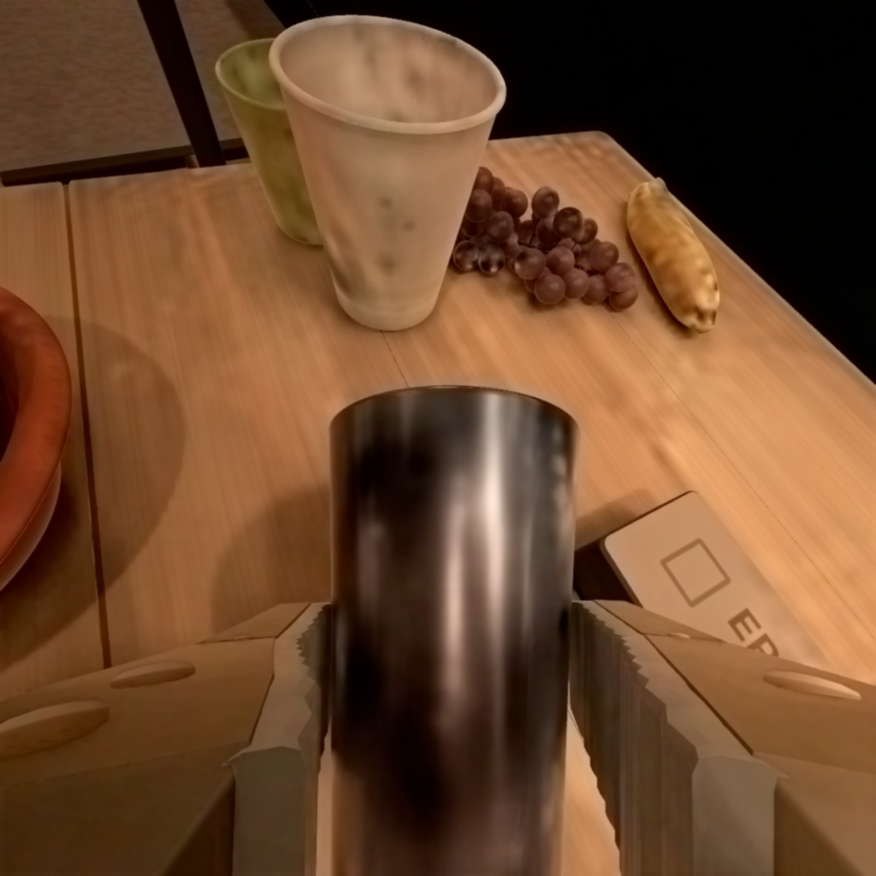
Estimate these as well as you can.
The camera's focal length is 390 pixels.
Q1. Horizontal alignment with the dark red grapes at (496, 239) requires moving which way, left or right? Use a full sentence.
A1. With respect to the fingers, the dark red grapes at (496, 239) is located on the right.

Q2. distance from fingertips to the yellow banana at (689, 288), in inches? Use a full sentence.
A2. The yellow banana at (689, 288) sits 10 inches from the gripper's fingertips.

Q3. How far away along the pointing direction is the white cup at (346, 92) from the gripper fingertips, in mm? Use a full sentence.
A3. Projected onto the approach axis, the distance from the fingertips to the white cup at (346, 92) comes to 39 millimetres.

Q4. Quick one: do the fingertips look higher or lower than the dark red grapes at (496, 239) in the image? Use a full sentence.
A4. The fingertips are lower in the image.

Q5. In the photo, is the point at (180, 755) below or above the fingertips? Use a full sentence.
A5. The point at (180, 755) appears below the fingertips in the photo.

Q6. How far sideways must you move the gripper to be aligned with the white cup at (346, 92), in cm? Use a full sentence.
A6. The sideways correction needed to align the end effector with the white cup at (346, 92) is 4 centimetres left.

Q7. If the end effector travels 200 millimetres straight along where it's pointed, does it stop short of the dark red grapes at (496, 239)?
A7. no

